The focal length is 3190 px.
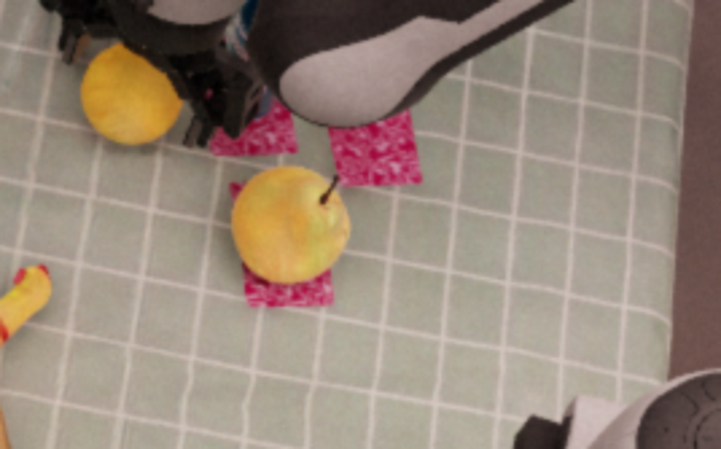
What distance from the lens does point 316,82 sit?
66.65 inches

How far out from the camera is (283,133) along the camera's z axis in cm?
203.0

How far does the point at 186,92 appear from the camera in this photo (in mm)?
1913

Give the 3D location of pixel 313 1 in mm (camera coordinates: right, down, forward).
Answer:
(-25, -118, 1683)

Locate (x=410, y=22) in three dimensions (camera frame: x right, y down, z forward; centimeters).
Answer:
(2.6, -10.5, 166.1)

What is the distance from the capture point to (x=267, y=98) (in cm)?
200.2

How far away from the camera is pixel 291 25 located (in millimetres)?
1684

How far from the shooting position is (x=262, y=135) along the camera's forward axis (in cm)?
202.4

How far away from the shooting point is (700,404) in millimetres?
1272

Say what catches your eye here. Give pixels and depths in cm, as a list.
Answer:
- yellow rubber chicken toy (28,299): 190.7 cm
- yellow pear (299,213): 191.8 cm

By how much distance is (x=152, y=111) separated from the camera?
1.953 m
